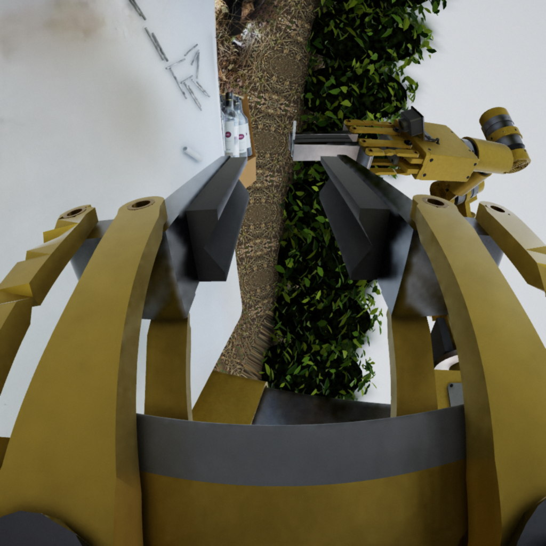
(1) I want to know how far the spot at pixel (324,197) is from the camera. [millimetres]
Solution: 117
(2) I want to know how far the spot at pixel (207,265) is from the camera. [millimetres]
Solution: 71
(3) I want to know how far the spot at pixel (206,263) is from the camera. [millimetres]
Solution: 71
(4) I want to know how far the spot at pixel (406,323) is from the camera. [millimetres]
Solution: 60
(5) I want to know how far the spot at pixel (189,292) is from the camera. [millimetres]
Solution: 66
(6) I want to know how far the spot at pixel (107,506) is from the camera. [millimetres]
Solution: 10
